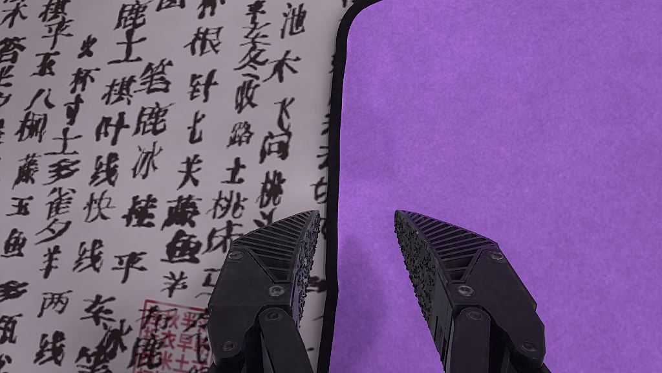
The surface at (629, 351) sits 22.1 centimetres from the camera.
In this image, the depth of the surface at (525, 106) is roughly 24.0 centimetres.
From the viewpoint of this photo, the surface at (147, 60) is 27.4 centimetres away.
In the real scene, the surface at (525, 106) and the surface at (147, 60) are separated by 23.5 centimetres, point to point.
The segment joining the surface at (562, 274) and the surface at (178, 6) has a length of 28.3 centimetres.
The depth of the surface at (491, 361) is 12.2 centimetres.
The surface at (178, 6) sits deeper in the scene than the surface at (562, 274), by 4.7 centimetres.
